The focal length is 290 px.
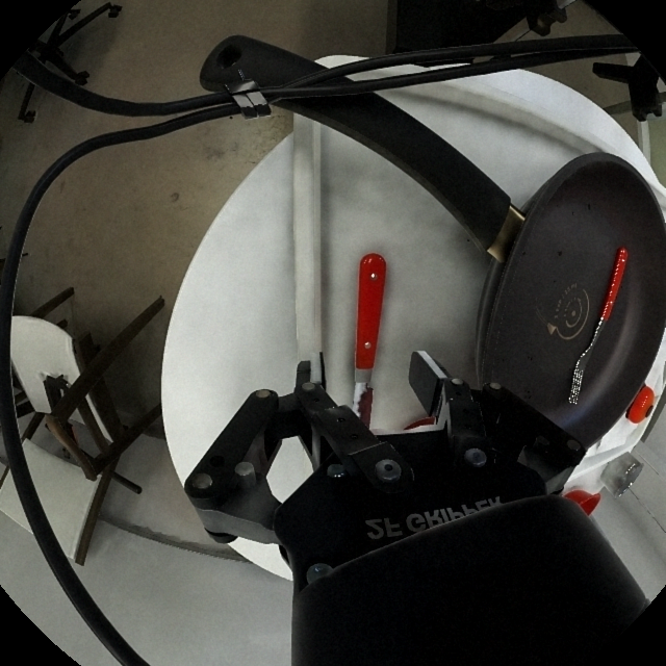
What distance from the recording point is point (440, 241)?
197mm

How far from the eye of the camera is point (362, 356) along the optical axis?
8.44 inches

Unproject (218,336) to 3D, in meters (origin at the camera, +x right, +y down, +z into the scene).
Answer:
(-0.091, 0.003, 0.216)

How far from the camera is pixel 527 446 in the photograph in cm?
8.6

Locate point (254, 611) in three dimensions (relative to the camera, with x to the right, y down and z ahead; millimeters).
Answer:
(-207, 733, 484)

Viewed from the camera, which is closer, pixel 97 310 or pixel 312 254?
pixel 312 254

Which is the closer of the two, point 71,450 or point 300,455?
point 300,455

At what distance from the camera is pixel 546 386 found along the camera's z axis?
0.816 feet

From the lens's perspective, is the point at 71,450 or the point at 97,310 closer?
the point at 71,450

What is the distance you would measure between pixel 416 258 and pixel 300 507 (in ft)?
0.598

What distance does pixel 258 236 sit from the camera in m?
0.193

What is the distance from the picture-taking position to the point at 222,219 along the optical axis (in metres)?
0.186

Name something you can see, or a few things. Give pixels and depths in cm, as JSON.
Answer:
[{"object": "red handled cutlery", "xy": [615, 280], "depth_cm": 20.2}, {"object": "red handled knife", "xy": [363, 353], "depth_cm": 21.3}]

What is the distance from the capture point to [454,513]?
0.195 feet

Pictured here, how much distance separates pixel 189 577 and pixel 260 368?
0.799m

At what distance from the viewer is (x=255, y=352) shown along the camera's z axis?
0.223 metres

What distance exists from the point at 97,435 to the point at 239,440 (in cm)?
78.8

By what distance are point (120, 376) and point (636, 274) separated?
1.570 m
